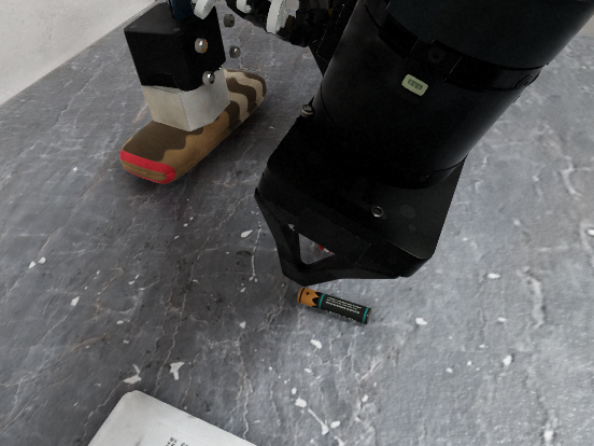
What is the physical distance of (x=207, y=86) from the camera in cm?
21.6

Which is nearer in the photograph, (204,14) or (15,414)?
(204,14)

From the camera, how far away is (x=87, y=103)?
503mm

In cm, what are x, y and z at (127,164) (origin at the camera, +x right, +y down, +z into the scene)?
(-13.6, -4.7, 38.9)

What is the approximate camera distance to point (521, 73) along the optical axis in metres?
0.149

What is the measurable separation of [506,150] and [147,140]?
0.929 feet

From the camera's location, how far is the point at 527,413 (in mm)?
256

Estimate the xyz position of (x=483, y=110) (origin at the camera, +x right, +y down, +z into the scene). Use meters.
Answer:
(0.057, -0.034, 0.159)

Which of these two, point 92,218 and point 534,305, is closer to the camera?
point 534,305

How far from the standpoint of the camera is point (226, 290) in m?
0.318

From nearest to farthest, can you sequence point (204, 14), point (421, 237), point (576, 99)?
point (421, 237), point (204, 14), point (576, 99)

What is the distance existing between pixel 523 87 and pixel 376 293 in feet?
0.583

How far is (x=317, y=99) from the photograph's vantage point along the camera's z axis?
0.623 ft

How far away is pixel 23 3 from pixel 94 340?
1.496 ft

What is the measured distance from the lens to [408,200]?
7.25 inches

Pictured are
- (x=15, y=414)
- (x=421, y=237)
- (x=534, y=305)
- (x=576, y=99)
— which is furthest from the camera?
(x=576, y=99)

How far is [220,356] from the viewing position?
0.283 metres

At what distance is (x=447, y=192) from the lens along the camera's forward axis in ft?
0.634

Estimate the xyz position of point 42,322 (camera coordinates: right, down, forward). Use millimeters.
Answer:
(-162, 63, 304)

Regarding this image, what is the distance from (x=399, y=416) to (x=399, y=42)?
18.4 cm

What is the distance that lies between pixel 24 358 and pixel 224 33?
0.455 meters

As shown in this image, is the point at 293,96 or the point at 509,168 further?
the point at 293,96

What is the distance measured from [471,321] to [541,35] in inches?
7.70
